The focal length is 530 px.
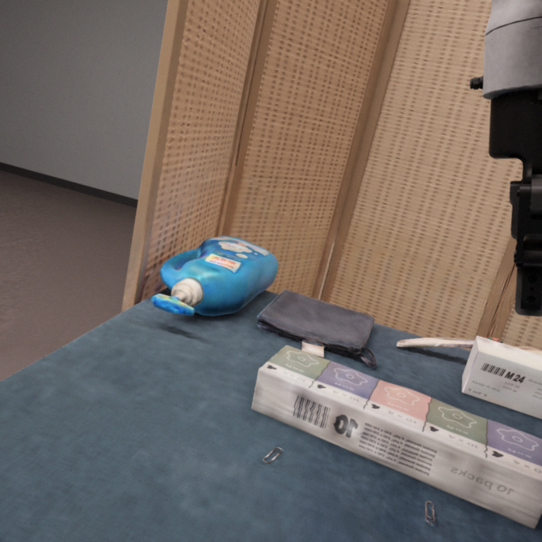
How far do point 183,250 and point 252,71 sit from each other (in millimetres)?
444

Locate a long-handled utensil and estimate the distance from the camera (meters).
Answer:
[441, 342], 0.773 meters

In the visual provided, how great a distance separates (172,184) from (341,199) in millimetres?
855

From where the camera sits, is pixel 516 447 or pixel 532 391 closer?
pixel 516 447

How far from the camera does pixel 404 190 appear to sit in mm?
1513

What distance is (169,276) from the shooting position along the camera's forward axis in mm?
736

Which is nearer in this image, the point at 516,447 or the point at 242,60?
the point at 516,447

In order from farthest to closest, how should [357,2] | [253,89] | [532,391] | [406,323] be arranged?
[406,323] > [357,2] > [253,89] > [532,391]

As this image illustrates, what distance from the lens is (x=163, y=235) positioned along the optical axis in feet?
2.678

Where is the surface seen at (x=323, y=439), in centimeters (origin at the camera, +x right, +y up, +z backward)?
(5.1, -16.2, -51.3)

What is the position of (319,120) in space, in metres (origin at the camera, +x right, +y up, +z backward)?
(0.126, 0.387, -1.373)

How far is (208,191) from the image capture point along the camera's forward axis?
101.8cm

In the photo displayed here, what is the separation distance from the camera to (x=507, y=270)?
1.409 metres

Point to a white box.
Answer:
(504, 367)

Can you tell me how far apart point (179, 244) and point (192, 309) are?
0.291 metres

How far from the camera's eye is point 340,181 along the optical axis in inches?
61.03

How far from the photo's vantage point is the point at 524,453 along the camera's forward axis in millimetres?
474

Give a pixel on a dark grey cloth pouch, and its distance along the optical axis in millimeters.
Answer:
(314,328), 729 millimeters

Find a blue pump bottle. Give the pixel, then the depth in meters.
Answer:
(236, 262), 0.753 meters

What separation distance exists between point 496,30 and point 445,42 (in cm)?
113.2

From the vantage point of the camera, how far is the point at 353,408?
1.616 feet
